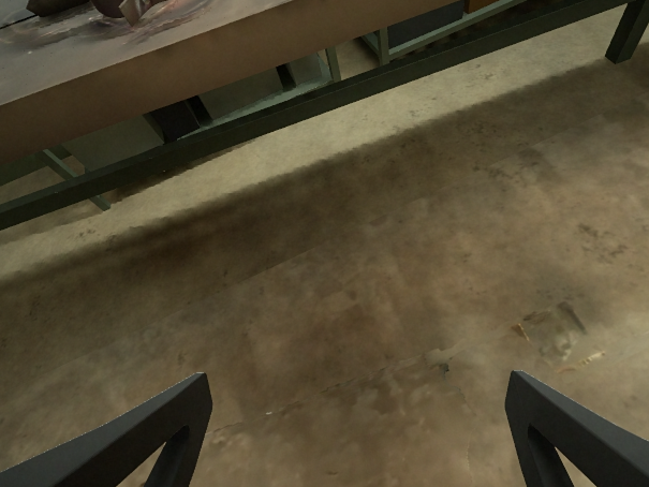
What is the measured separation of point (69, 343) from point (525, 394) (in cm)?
140.1

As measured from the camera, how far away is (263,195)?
1.33m

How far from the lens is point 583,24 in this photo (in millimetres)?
1433

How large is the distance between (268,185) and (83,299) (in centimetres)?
72.4

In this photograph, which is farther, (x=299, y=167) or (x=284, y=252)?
(x=299, y=167)

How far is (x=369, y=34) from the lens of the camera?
4.952ft

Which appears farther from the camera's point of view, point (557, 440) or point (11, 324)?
point (11, 324)

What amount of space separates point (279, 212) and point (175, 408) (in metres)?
1.19

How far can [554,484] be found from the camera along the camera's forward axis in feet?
0.27

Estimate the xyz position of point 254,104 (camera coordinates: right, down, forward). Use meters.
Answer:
(-0.260, -0.523, 1.430)

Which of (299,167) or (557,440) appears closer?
(557,440)

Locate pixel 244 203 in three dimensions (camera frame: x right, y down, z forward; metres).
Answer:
(-0.282, -0.141, 1.327)

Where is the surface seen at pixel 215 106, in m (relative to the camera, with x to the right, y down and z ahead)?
(-0.397, -0.498, 1.392)

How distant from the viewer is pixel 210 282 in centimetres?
117.9

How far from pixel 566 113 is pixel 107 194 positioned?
1714 mm

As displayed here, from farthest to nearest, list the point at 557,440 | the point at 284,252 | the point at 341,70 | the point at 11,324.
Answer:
the point at 341,70 → the point at 11,324 → the point at 284,252 → the point at 557,440

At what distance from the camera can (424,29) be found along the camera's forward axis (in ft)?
4.63

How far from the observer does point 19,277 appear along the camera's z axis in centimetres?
137.8

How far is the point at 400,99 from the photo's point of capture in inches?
56.47

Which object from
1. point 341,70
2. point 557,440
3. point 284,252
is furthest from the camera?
point 341,70

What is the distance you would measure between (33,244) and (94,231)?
25.4cm

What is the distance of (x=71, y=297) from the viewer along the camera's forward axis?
127.4 centimetres

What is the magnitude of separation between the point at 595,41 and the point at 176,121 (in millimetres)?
1583
